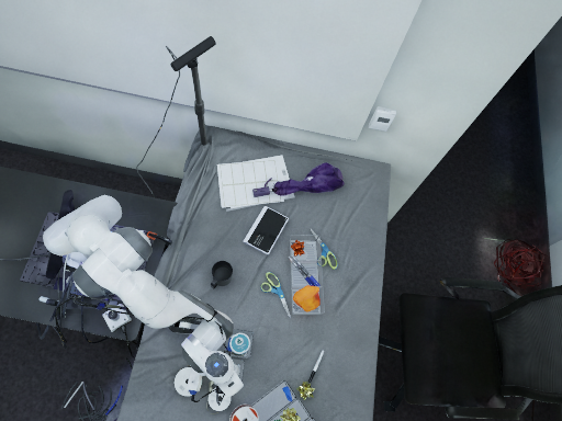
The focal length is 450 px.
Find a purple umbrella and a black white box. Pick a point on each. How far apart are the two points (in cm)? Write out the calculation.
Purple umbrella: pixel (321, 183), depth ≈ 200.1 cm
Black white box: pixel (273, 225), depth ≈ 195.0 cm
Difference across the image ≈ 27.8 cm
Depth difference = 200.1 − 195.0 = 5.1 cm
Distance = √(difference across the image² + depth difference²) = √(27.8² + 5.1²) = 28.3 cm
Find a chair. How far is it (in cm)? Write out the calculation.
Pixel: (438, 357)
Edges: (468, 417), (473, 279)
Span in the image = √((473 − 468)² + (417 − 279)²) = 138 px
Real span ≈ 58.7 cm
Distance = focal length × real span / span in the image = 450 × 58.7 / 138 = 191.4 cm
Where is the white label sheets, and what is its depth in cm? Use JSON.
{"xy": [240, 180], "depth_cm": 203.5}
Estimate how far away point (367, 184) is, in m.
2.096
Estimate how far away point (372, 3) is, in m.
1.376
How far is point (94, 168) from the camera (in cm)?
277.8
